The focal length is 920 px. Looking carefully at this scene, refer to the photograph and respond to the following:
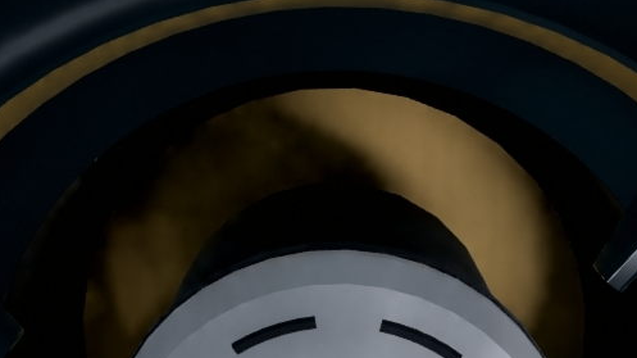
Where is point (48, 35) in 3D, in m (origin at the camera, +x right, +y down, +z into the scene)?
(-0.038, -0.020, 0.129)

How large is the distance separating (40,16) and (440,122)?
0.333ft

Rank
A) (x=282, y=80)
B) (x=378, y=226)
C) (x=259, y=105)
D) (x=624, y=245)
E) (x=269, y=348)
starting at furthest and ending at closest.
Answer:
1. (x=259, y=105)
2. (x=282, y=80)
3. (x=378, y=226)
4. (x=269, y=348)
5. (x=624, y=245)

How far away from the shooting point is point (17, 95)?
0.109 metres

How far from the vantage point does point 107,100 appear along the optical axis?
0.136 meters

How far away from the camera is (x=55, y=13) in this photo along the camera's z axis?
0.127 m

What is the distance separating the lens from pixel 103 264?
210 mm

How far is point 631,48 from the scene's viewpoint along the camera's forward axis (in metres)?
0.130

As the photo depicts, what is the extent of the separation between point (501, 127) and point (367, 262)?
6.0 centimetres

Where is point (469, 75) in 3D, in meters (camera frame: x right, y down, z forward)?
(0.022, -0.015, 0.136)

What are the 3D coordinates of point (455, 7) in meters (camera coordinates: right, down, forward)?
(0.016, -0.020, 0.109)

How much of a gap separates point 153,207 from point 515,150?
0.271 ft

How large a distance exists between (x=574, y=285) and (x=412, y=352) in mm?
100

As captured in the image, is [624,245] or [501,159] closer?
[624,245]

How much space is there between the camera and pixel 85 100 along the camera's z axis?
0.136 m

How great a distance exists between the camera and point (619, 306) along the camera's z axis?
0.180 meters

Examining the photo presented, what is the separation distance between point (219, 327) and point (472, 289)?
0.035 meters

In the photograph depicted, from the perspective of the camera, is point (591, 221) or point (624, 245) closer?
point (624, 245)

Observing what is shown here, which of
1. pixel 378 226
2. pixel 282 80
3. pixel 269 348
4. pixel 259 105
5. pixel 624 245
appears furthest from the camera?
pixel 259 105

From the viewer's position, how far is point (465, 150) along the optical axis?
0.671 feet

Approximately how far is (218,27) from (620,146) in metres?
0.062

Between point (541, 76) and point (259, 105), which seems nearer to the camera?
point (541, 76)

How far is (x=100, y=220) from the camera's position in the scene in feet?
0.578
